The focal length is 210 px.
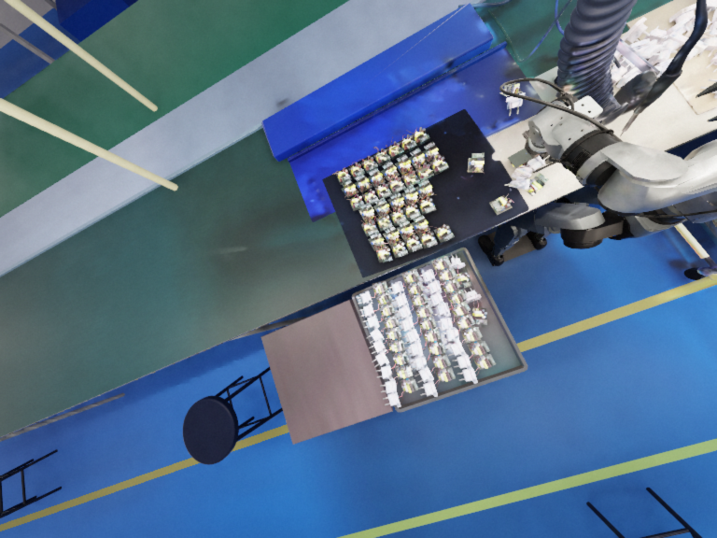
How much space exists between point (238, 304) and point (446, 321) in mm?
708

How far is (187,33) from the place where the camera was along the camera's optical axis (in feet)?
3.182

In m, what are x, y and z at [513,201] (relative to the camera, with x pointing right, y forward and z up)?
(0.441, 0.608, 0.193)

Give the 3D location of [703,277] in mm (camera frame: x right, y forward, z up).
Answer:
(1715, 1058, -44)

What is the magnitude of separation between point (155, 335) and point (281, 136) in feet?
2.894

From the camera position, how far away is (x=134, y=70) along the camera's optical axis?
1008 millimetres

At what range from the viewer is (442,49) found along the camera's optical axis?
68.9cm

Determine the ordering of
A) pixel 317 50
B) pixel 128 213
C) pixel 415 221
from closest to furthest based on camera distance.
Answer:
1. pixel 415 221
2. pixel 317 50
3. pixel 128 213

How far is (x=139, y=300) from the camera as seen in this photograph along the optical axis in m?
0.842

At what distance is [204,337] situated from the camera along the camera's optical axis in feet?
2.511

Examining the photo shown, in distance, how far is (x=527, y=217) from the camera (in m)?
0.807

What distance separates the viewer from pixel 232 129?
2.804 feet

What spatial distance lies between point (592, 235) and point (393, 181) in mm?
605

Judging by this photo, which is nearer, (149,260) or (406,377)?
(406,377)

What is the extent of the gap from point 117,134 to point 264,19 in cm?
83.9

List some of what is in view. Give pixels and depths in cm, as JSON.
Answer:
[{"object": "blue panel", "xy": [407, 73], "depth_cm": 70.3}, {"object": "black mat", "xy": [458, 191], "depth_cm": 65.3}]

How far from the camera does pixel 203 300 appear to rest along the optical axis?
30.89 inches

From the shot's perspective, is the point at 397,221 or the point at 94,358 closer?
the point at 397,221
